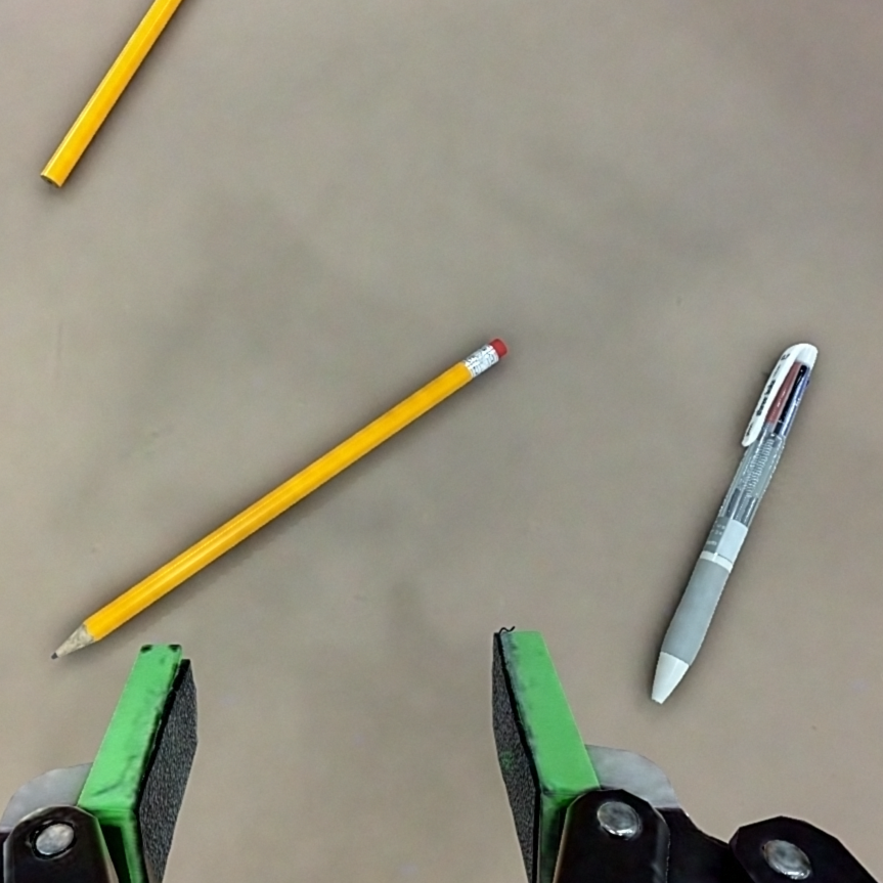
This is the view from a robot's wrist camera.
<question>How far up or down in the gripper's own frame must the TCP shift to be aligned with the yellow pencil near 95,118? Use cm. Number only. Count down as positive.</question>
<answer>-10</answer>
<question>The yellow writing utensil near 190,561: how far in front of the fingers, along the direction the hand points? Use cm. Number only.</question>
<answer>10</answer>
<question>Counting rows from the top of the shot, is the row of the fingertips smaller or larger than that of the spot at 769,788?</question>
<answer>smaller</answer>
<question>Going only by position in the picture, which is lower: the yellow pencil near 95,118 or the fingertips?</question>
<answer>the fingertips</answer>
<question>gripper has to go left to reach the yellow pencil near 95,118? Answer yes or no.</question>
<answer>yes</answer>
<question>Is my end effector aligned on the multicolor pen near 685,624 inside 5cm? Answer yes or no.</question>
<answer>no</answer>
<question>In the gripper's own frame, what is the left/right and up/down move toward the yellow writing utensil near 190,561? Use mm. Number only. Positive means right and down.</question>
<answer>(-50, 34)</answer>
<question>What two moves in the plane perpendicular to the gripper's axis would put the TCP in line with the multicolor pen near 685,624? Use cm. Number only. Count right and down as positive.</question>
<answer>(11, 6)</answer>
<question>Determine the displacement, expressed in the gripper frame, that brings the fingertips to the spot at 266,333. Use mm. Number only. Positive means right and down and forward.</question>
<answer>(-28, -29, 149)</answer>
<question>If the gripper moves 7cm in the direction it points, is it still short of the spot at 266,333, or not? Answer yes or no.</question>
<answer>yes</answer>
